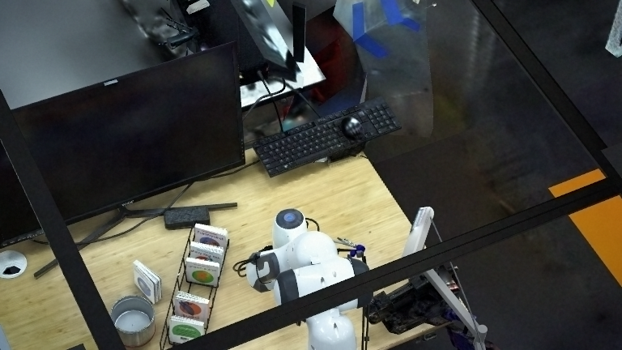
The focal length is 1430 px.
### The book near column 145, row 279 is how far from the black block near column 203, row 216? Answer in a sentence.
The direct distance between the black block near column 203, row 216 and the book near column 145, row 279 works out to 0.29 metres.

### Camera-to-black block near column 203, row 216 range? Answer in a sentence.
The distance between the lens and the black block near column 203, row 216 is 3.98 metres.

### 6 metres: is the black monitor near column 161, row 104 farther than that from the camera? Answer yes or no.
no

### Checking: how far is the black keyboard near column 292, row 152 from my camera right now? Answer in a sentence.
The z-distance from the camera to the black keyboard near column 292, row 152 is 4.08 metres.

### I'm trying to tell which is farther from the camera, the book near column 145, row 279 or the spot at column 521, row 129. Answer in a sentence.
Ranking the book near column 145, row 279 and the spot at column 521, row 129 by depth, the farther comes out as the spot at column 521, row 129.

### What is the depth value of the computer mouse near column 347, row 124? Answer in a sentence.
By my estimate, the computer mouse near column 347, row 124 is 4.12 metres from the camera.

